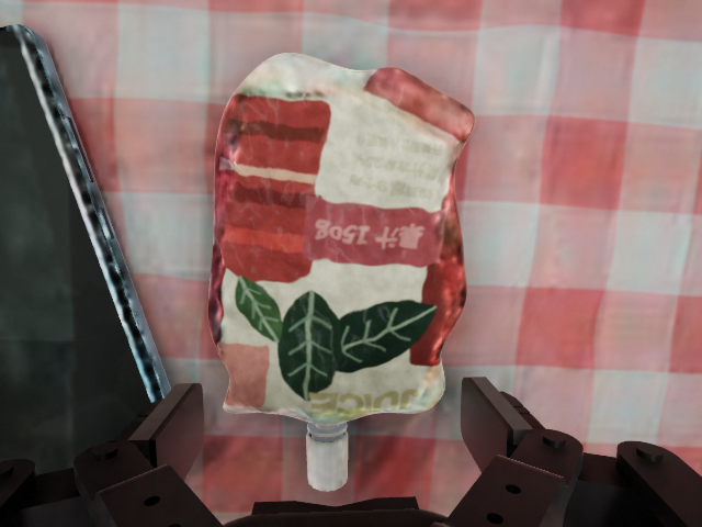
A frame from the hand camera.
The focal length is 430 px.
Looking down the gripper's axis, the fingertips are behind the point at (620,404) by 0.6 in.
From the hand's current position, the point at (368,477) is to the right.
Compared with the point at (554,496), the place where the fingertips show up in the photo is higher.
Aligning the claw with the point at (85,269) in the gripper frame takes 3.3 in left and 1.8 in up.
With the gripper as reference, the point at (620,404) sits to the right.
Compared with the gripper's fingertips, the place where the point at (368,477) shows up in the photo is lower.
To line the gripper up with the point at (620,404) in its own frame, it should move 4.5 in right and 0.5 in down.
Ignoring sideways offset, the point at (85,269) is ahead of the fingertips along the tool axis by 0.3 in.
